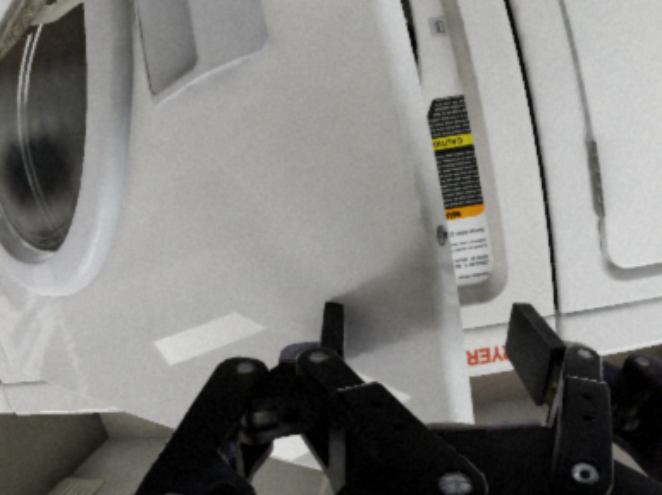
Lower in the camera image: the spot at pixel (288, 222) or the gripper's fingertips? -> the gripper's fingertips
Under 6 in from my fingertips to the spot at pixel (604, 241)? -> nope
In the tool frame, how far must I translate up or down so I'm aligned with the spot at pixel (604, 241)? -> 0.9 in down
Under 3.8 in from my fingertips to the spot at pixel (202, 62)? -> nope
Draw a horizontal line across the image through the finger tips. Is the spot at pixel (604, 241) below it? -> nope
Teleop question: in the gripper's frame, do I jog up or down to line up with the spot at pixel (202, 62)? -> up
